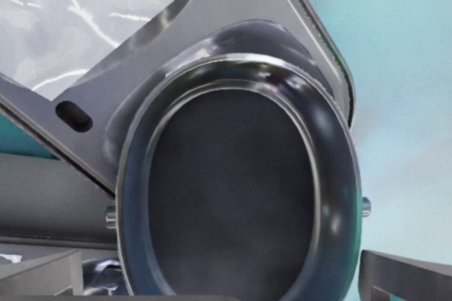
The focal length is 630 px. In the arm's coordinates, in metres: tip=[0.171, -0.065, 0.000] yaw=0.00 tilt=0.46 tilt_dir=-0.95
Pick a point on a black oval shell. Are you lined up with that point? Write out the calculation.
Black oval shell: at (262, 180)
Where the gripper would land: (209, 241)
Error right in the picture ≈ 0.020 m
Error up in the picture ≈ 0.015 m
Picture right, in the arm's axes = (cos(yaw), sin(yaw)) = (cos(0.00), sin(0.00)) = (1.000, 0.000)
Picture up, in the arm's axes = (-sin(yaw), cos(yaw)) = (0.000, 1.000)
Move = error right × picture right + error up × picture up = 0.020 × (1.000, 0.000) + 0.015 × (0.000, 1.000) = (0.020, 0.015) m
Target = tip + move = (0.171, -0.065) + (0.020, 0.015) = (0.191, -0.050) m
Distance to move = √(0.020² + 0.015²) = 0.025 m
Lined up (within 0.02 m)? 0.025 ≥ 0.02, so no
